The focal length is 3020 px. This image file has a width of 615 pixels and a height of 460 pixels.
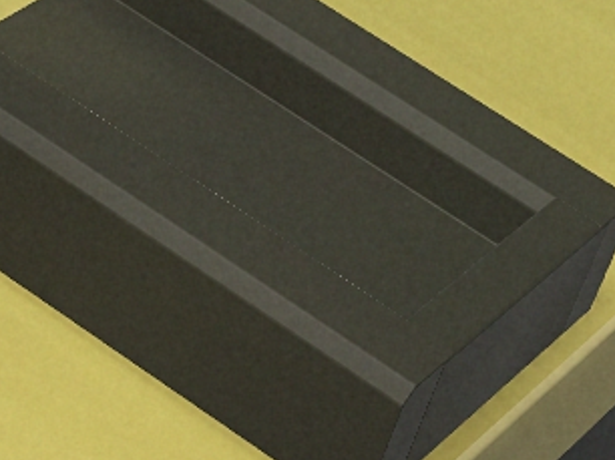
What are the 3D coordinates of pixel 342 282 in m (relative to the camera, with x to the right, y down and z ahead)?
(0.004, 0.006, 0.337)

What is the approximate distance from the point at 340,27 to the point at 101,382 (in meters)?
0.060

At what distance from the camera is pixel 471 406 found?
35.2 centimetres

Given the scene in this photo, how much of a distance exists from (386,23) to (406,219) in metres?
0.057

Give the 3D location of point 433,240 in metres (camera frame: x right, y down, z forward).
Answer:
(0.015, 0.001, 0.362)

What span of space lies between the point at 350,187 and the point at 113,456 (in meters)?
0.051

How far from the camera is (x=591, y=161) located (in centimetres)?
40.2

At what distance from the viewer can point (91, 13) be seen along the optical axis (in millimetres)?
379

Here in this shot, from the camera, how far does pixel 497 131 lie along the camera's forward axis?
1.204 ft

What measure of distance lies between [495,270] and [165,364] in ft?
0.129

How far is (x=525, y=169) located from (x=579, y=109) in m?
0.050

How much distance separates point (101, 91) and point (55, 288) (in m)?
0.030

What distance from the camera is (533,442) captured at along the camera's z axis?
373 mm

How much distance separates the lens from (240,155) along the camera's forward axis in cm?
36.5

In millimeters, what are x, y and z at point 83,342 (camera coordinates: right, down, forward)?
(-26, 13, 347)

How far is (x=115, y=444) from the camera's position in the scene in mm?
335

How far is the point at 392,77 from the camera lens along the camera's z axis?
0.370 meters

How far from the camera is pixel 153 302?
0.340 m
